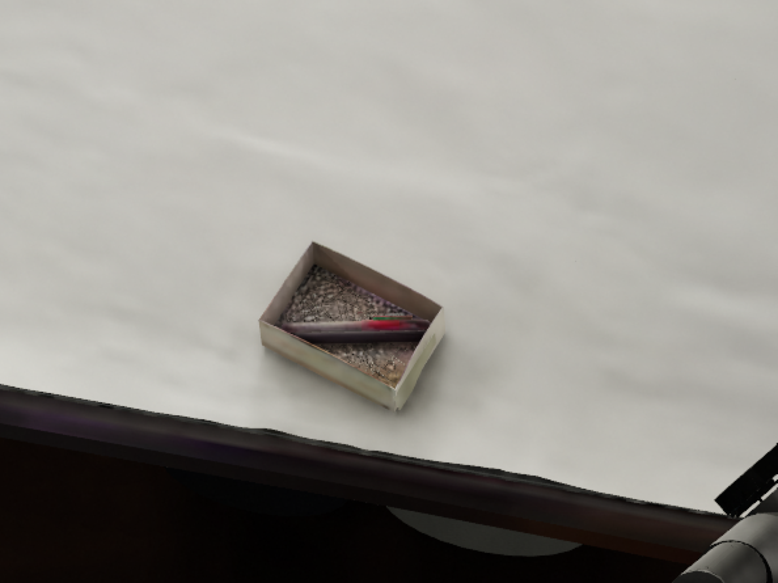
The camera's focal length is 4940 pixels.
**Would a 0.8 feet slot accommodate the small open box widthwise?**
Yes.

